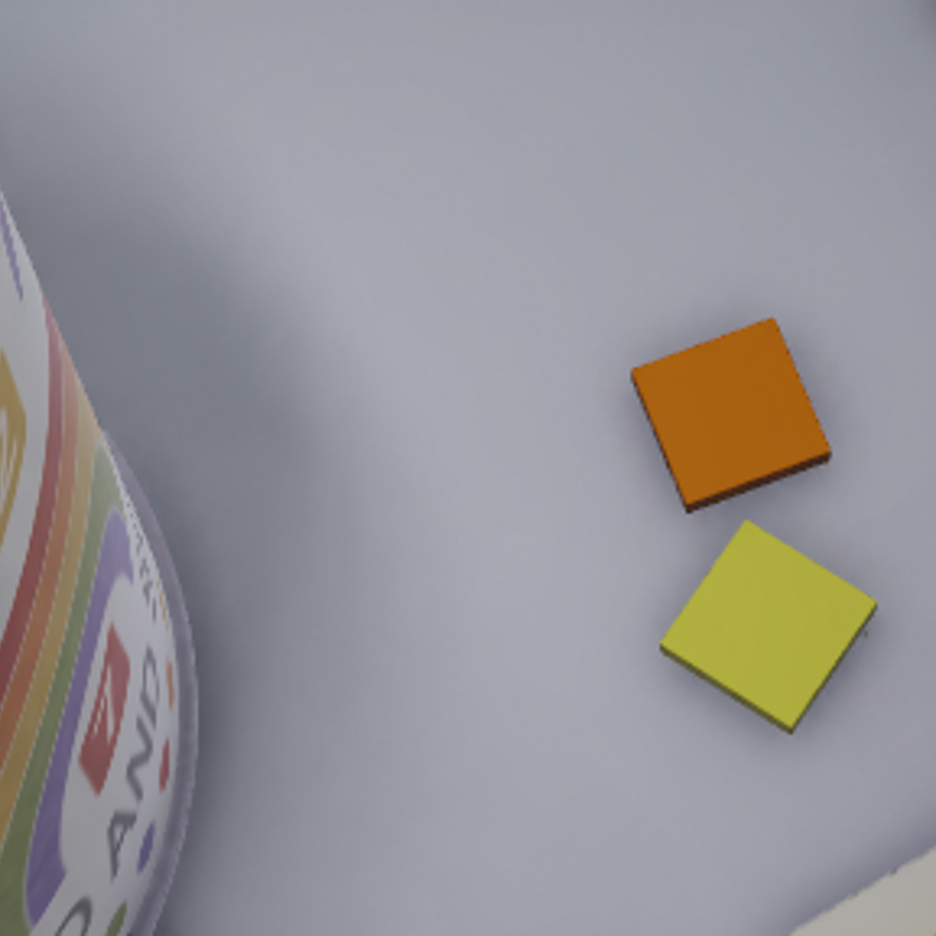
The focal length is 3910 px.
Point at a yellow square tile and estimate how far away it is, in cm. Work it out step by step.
Pixel: (788, 606)
Edges: (702, 582), (835, 671)
Span in pixels = √((835 − 702)² + (671 − 582)²) = 160 px
True span ≈ 2.6 cm
Depth = focal length × true span ÷ span in pixels = 3910 × 2.6 ÷ 160 = 63.5 cm
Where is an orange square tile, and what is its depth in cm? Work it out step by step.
Pixel: (719, 404)
Edges: (656, 442), (805, 387)
Span in pixels = √((805 − 656)² + (442 − 387)²) = 159 px
True span ≈ 2.7 cm
Depth = focal length × true span ÷ span in pixels = 3910 × 2.7 ÷ 159 = 66.4 cm
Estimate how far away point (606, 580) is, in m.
0.648
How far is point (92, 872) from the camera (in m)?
0.594
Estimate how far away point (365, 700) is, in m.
0.645
